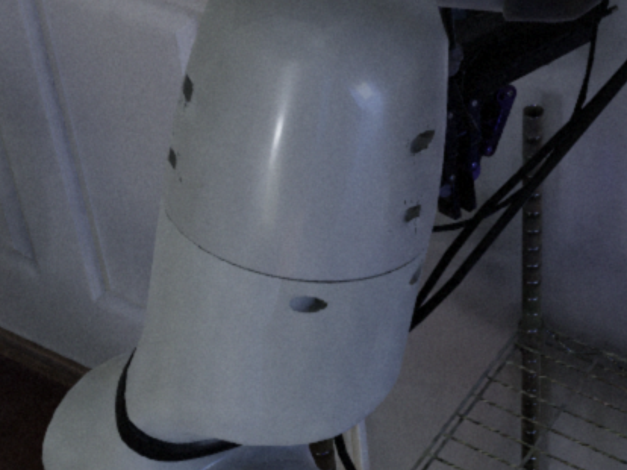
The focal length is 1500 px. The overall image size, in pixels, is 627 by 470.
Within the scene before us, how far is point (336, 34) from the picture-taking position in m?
0.525

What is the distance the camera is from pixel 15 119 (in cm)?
206.3

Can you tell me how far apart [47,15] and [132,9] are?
0.495ft

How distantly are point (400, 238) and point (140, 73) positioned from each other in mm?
1313

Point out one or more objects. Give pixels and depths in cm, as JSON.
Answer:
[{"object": "shoe rack", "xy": [529, 331], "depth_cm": 164.7}]

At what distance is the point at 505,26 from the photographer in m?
1.070

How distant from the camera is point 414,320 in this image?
666 mm

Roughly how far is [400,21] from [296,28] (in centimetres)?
3.9

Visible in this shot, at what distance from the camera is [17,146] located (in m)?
2.104

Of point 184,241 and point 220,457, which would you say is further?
point 220,457

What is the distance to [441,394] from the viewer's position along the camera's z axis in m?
1.890

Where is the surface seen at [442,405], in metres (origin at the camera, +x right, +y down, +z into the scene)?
(0.164, 0.216, 1.903)

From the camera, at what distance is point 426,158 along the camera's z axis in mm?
561

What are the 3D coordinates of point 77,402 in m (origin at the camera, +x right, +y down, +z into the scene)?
(-0.114, 0.081, 0.728)

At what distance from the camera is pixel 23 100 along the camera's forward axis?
202.5cm

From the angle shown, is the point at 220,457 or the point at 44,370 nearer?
the point at 220,457

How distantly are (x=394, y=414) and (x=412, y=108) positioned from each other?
146.4 centimetres

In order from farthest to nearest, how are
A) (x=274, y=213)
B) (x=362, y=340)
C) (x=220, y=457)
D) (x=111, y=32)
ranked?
1. (x=111, y=32)
2. (x=220, y=457)
3. (x=362, y=340)
4. (x=274, y=213)
